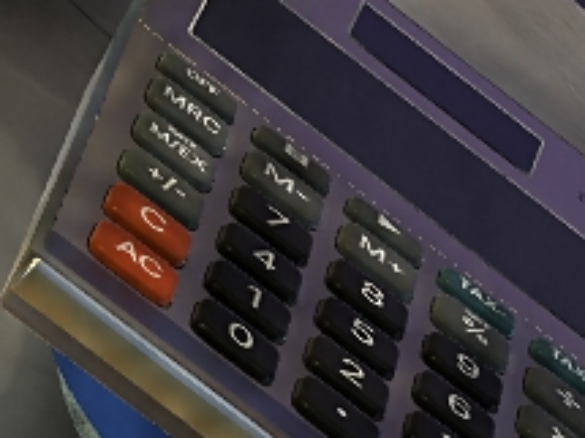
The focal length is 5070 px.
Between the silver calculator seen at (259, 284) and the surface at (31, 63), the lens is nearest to the silver calculator seen at (259, 284).
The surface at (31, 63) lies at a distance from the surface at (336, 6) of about 82 mm.
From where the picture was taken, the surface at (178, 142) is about 737 mm away.
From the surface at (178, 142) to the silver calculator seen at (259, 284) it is 28 mm.
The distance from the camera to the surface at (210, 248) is 721 mm.
